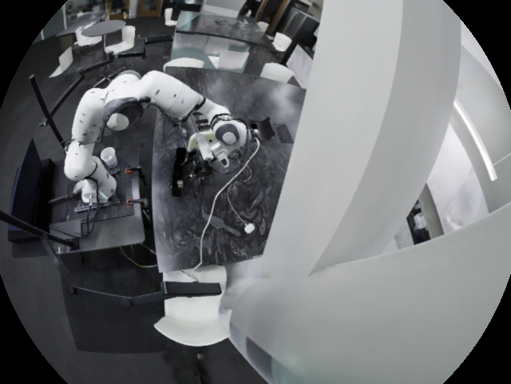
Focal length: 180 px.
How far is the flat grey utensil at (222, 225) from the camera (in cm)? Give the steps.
Actual span ≈ 18.6 cm
Edges: (210, 219), (240, 234)
Span in the image = sqrt((240 - 210)^2 + (234 - 219)^2) = 34 px
Depth = focal length * actual span / span in the image = 180 * 18.6 / 34 = 98.5 cm
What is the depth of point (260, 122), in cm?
146.7
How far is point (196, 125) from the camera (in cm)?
100.2
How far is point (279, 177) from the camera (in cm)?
128.8
